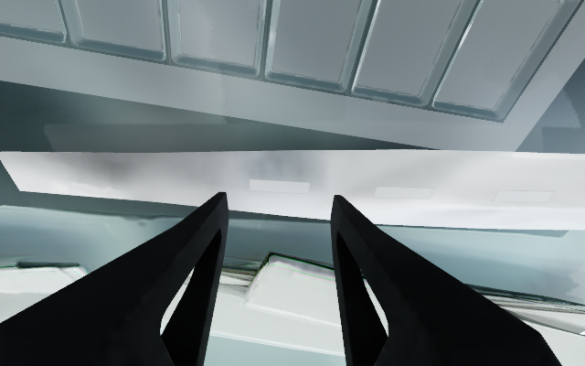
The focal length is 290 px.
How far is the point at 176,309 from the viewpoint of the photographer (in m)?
0.092

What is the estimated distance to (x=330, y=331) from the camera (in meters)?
0.189

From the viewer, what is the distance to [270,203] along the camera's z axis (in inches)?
5.19

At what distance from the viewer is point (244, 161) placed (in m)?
0.118

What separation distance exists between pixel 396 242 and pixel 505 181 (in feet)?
0.277

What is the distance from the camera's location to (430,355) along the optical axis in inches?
1.77

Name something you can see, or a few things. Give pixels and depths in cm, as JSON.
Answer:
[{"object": "long white strip", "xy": [560, 174], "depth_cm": 12.4}, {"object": "thin strip", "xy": [419, 195], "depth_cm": 12.8}]

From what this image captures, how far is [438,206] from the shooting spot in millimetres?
134

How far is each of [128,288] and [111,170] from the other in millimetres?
85

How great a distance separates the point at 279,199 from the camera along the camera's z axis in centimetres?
13.0

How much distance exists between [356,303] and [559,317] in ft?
0.639

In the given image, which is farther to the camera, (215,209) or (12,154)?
(12,154)

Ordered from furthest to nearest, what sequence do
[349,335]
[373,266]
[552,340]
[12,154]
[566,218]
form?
[552,340], [566,218], [12,154], [349,335], [373,266]

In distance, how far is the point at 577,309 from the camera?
0.192 metres

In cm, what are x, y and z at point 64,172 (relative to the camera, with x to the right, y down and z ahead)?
(-9.6, -0.4, 12.1)

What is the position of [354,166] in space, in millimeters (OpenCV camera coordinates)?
(26, -7, 120)

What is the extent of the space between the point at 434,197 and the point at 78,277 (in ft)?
0.625

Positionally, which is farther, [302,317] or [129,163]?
[302,317]
